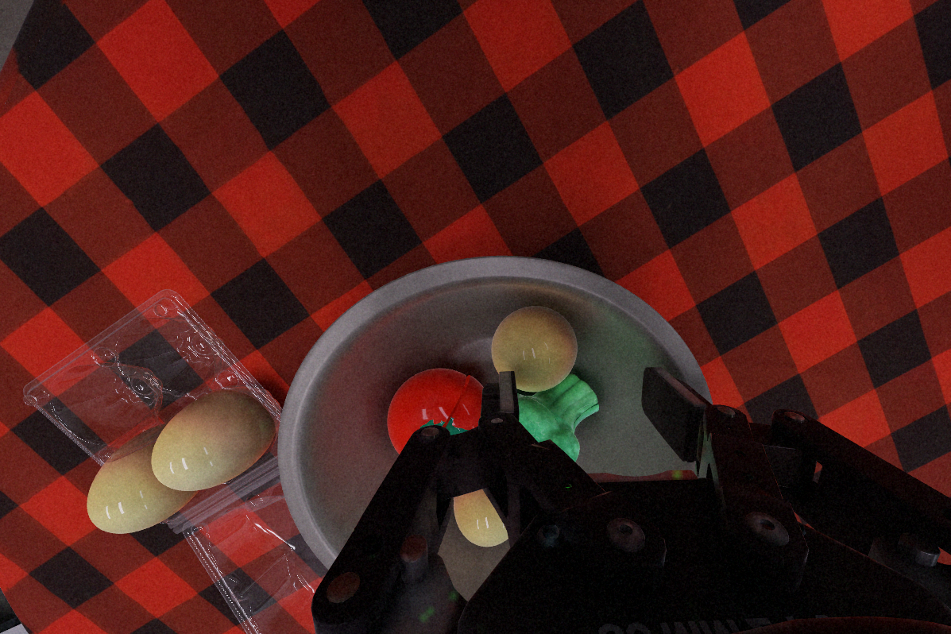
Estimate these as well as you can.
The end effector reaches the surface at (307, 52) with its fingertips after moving 12.8 centimetres to the left, 15.2 centimetres up and 6.3 centimetres forward.
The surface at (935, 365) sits 26.5 centimetres from the gripper's fingertips.
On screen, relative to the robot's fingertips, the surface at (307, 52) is higher.
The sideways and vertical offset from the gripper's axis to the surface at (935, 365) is 25.6 centimetres to the right and 2.2 centimetres down.
